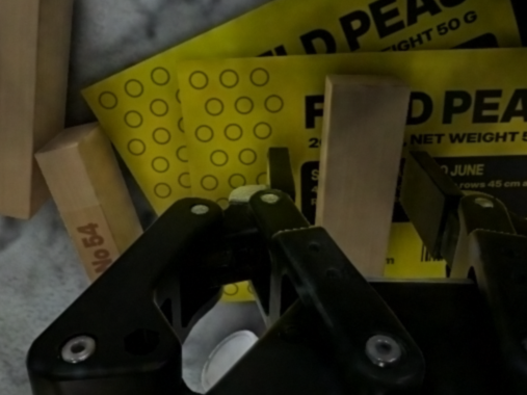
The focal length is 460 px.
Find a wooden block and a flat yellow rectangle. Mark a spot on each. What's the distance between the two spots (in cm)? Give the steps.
Wooden block: at (354, 195), depth ≈ 15.9 cm
Flat yellow rectangle: at (472, 1), depth ≈ 15.3 cm
Gap across the image ≈ 7.6 cm
Depth gap = 15.9 - 15.3 = 0.6 cm
Straight-line distance = √(gap across the image² + depth gap²) = √(7.6² + 0.6²) = 7.6 cm
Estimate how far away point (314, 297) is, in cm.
8.1
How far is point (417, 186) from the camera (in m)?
0.15
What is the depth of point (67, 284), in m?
0.20
